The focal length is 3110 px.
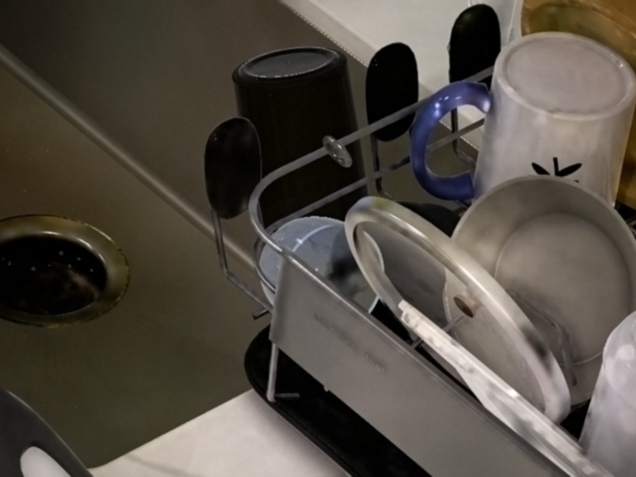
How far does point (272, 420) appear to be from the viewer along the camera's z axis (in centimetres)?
171.9

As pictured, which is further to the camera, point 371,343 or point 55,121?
point 55,121

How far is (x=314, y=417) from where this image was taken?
1712 millimetres

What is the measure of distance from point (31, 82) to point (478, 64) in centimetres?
59.0

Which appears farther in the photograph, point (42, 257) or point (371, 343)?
point (42, 257)

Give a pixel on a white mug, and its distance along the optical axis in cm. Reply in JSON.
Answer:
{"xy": [561, 132], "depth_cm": 170.6}

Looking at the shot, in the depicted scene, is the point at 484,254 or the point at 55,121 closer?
the point at 484,254

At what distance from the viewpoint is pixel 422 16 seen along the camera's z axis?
2034 mm

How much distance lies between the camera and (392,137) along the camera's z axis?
1782 mm

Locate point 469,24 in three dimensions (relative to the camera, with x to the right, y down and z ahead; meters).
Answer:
(0.087, -0.123, 1.788)

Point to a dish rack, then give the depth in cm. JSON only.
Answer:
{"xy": [332, 354], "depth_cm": 163.0}

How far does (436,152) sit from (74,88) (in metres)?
0.385

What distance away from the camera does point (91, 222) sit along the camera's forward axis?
2211mm

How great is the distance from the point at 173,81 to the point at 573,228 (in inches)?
22.06

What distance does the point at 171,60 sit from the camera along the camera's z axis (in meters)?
2.174

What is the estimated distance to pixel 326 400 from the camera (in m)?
1.724

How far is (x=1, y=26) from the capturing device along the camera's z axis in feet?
7.617

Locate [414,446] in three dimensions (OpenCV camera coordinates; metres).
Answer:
(0.050, 0.108, 1.606)

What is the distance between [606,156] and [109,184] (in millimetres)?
597
